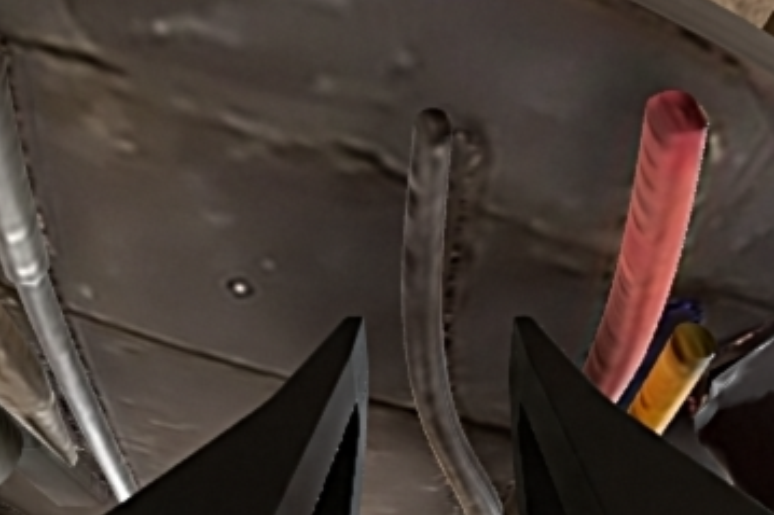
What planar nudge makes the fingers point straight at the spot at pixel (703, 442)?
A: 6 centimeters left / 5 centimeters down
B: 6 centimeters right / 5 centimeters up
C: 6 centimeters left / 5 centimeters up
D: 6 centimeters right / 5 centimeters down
D
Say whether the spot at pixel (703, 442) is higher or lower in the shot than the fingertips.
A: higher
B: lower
B
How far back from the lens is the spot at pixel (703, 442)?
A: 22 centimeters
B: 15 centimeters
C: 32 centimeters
B
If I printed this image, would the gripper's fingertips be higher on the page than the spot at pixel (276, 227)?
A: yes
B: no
B
